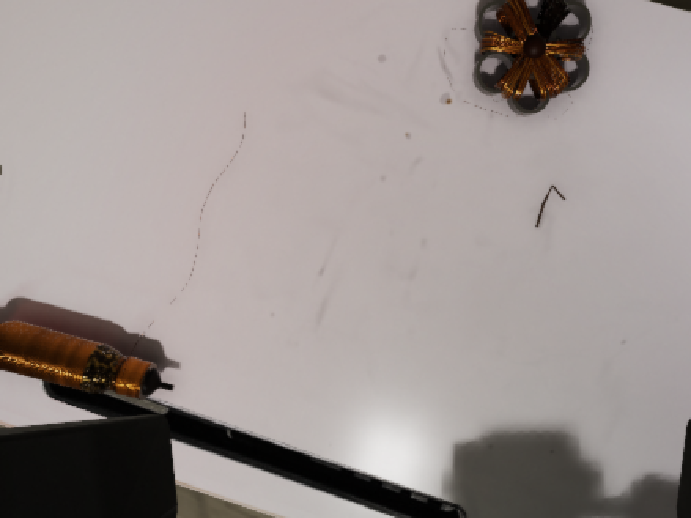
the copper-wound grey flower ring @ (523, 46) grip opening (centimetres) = 7
